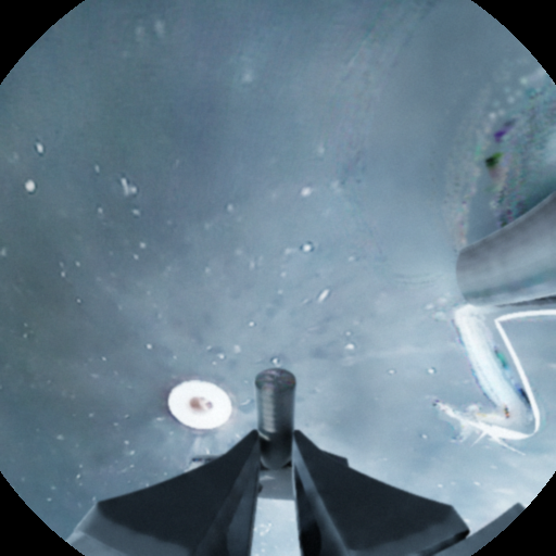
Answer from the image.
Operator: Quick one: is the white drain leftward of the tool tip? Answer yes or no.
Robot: Yes.
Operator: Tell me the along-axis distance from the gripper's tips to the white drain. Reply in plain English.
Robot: Roughly 10.6 centimeters.
